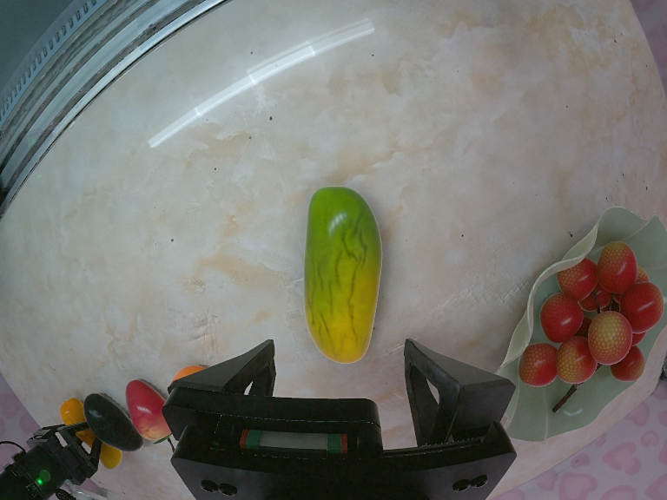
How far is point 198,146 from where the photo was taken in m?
0.19

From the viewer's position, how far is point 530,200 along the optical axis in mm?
203

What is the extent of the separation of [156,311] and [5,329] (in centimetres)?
35.0

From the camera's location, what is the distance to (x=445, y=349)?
239 mm

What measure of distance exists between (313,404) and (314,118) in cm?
17.1

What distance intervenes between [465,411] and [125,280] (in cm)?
26.9

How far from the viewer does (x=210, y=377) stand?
98 mm

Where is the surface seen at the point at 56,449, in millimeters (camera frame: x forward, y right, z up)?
(180, -306, -220)

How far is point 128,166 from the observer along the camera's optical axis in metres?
0.20

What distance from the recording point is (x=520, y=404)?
218 mm

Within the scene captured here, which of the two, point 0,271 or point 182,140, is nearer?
point 182,140

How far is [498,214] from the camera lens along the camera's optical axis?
20.6cm

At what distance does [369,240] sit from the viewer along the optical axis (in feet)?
0.58

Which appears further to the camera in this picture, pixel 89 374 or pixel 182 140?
pixel 89 374

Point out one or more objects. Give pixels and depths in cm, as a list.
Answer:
- dark avocado (94, 408): 23.7 cm
- red yellow strawberry (142, 418): 22.4 cm
- green yellow elongated fruit (345, 234): 17.3 cm

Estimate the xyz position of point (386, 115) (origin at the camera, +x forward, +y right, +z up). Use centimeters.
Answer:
(18.9, 3.6, 9.1)

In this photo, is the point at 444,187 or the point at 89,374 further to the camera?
the point at 89,374

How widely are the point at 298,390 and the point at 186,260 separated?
148 millimetres
